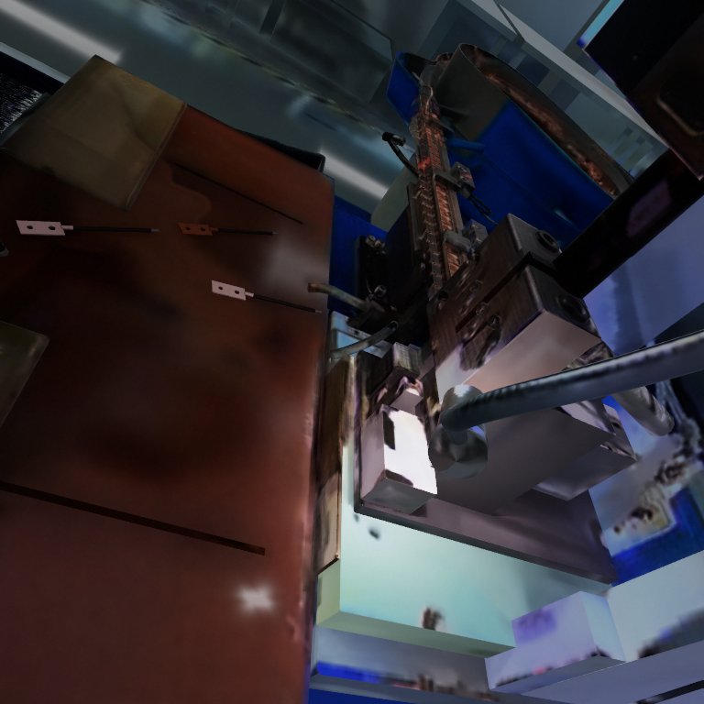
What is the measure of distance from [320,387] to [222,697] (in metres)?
0.23

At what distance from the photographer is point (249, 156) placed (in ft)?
2.04

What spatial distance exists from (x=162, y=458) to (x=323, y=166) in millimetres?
890

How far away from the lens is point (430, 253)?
0.50 meters

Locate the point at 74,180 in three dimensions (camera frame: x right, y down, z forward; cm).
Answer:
(-23.0, -14.3, 44.2)

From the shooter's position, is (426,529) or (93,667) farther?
(426,529)

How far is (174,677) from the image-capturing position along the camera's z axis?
0.873 ft

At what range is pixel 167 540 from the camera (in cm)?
30.5

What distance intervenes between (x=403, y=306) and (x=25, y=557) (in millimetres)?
367

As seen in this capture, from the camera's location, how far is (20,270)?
1.201 ft

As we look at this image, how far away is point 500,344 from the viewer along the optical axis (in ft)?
0.90

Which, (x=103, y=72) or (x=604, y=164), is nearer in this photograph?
(x=103, y=72)

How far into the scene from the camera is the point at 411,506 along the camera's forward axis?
0.34 m

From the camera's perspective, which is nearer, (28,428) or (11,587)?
(11,587)

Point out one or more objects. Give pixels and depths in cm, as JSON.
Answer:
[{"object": "bent grey tube", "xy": [464, 425], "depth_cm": 16.3}, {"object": "wire terminal", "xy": [43, 225], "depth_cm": 39.8}]

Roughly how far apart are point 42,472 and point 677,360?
12.07 inches

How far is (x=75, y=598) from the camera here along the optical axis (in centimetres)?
26.5

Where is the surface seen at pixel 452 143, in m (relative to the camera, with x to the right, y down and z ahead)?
(0.135, -0.280, 0.714)
